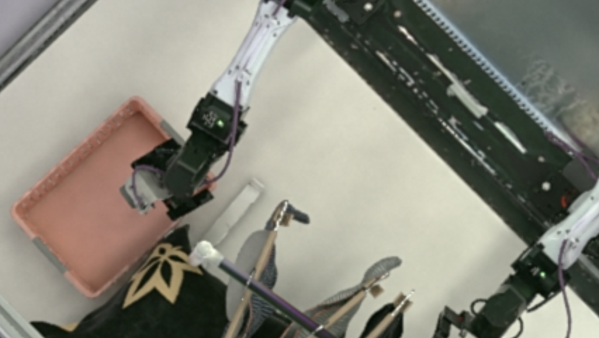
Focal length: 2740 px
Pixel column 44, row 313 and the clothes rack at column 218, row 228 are 33 cm apart.
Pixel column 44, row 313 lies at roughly 469 cm from the camera.
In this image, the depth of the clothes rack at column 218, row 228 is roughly 468 cm.
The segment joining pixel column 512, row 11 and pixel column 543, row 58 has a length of 10 cm.
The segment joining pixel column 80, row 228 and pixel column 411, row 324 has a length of 59 cm.
